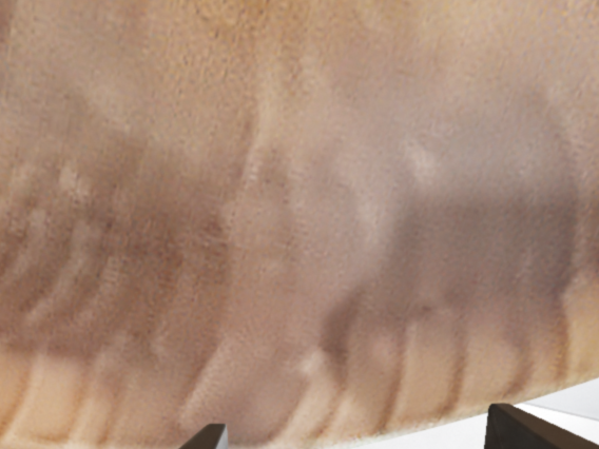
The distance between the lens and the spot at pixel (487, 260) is twelve centimetres.
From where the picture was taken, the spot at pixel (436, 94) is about eleven centimetres away.
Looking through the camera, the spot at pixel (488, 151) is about twelve centimetres away.
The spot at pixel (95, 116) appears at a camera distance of eleven centimetres.
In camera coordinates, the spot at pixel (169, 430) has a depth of fourteen centimetres.
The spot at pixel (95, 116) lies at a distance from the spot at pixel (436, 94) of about six centimetres.
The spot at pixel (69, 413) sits thirteen centimetres from the camera.
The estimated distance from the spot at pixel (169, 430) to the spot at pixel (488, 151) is nine centimetres.
